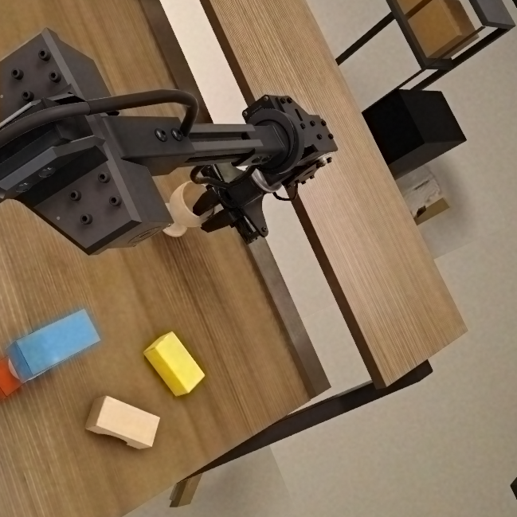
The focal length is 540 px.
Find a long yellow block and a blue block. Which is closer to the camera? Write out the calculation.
Long yellow block: at (176, 377), depth ≈ 57.0 cm
Blue block: at (44, 344), depth ≈ 41.3 cm
Comparison: 41.3 < 57.0
Closer to the camera: blue block
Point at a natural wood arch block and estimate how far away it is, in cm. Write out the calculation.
Pixel: (133, 424)
Opposite edges: (90, 410), (155, 434)
Apparent span = √((155 − 90)² + (434 − 410)²) = 69 px
Real span ≈ 6.7 cm
Distance from the camera = focal length × real span ÷ apparent span = 540 × 6.7 ÷ 69 = 52.4 cm
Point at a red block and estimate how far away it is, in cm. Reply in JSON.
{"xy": [1, 376], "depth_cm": 47.3}
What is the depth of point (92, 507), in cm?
50.2
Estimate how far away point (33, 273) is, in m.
0.554
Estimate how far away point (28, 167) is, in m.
0.232
